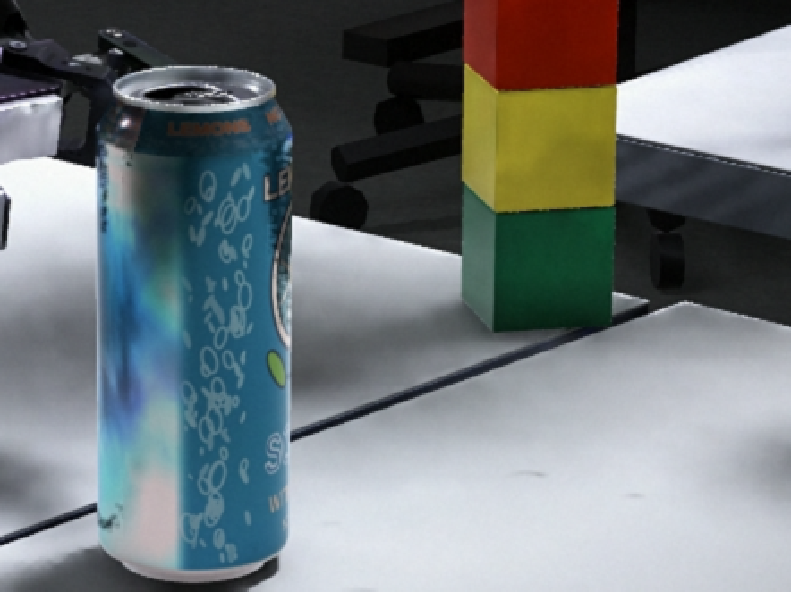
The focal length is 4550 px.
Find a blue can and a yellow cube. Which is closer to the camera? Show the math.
Blue can: pixel (222, 185), depth: about 149.2 cm
Yellow cube: pixel (528, 135), depth: about 179.2 cm
Depths: 149.2 < 179.2
Closer: blue can
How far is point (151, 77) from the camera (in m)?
1.536
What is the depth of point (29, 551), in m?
1.567
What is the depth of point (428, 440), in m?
1.684
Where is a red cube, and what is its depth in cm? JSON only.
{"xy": [546, 11], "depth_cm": 178.0}
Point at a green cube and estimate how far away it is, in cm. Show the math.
Pixel: (548, 247)
Endpoints: (535, 330), (538, 209)
Size in the image = sqrt((538 - 535)^2 + (330 - 209)^2) = 121 px
Actual size: about 5.0 cm
Depth = focal length * actual size / size in the image = 4550 * 5.0 / 121 = 188.0 cm
